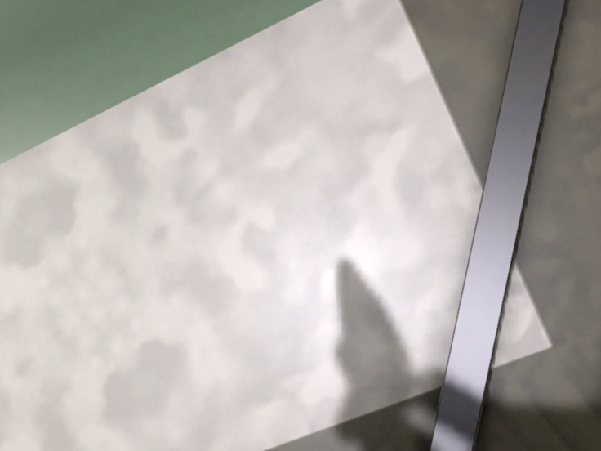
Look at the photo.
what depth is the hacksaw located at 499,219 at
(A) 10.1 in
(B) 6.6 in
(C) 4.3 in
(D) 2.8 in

A

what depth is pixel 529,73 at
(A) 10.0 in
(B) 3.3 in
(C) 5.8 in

A

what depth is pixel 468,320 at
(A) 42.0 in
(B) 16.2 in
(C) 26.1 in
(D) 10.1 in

D

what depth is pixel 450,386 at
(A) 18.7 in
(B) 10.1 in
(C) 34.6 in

B

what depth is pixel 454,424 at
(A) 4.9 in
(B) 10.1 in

B

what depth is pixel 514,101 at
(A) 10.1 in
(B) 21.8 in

A

